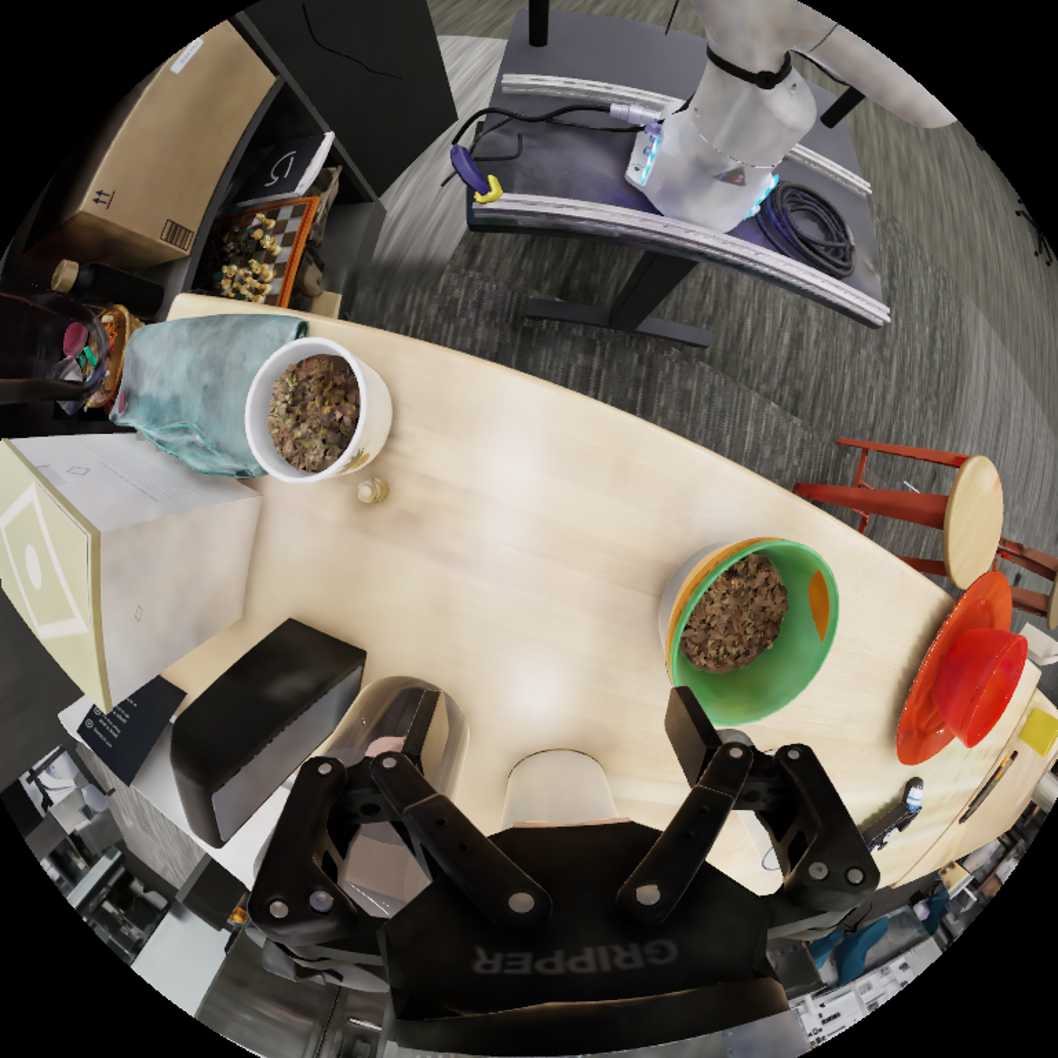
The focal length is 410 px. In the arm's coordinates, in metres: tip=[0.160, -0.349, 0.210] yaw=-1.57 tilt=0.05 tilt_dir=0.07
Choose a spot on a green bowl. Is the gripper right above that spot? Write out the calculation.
Green bowl: pixel (759, 682)
Spot straight below the gripper: (546, 598)
Gap right in the picture ~ 0.148 m
Gap up in the picture ~ -0.054 m
Picture right, in the arm's axes = (cos(yaw), sin(yaw)) = (cos(-1.57), sin(-1.57)) = (0.001, -1.000)
Picture up, in the arm's axes = (-sin(yaw), cos(yaw)) = (1.000, 0.001)
Move = gap right * picture right + gap up * picture up = 0.148 * (0.001, -1.000) + (-0.054) * (1.000, 0.001) = (-0.054, -0.148) m
Target = tip + move = (0.160, -0.349) + (-0.054, -0.148) = (0.106, -0.497) m
Distance to move = sqrt((-0.054)**2 + (-0.148)**2) = 0.158 m
Lined up (within 0.02 m)? 0.158 >= 0.02, so no
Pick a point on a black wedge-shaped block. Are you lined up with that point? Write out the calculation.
Black wedge-shaped block: pixel (313, 692)
Spot straight below the gripper: (546, 598)
Gap right in the picture ~ -0.139 m
Gap up in the picture ~ -0.039 m
Picture right, in the arm's axes = (cos(yaw), sin(yaw)) = (cos(-1.57), sin(-1.57)) = (0.001, -1.000)
Picture up, in the arm's axes = (-sin(yaw), cos(yaw)) = (1.000, 0.001)
Move = gap right * picture right + gap up * picture up = -0.139 * (0.001, -1.000) + (-0.039) * (1.000, 0.001) = (-0.039, 0.139) m
Target = tip + move = (0.160, -0.349) + (-0.039, 0.139) = (0.121, -0.210) m
Distance to move = sqrt((-0.039)**2 + 0.139**2) = 0.144 m
Lined up (within 0.02 m)? 0.144 >= 0.02, so no
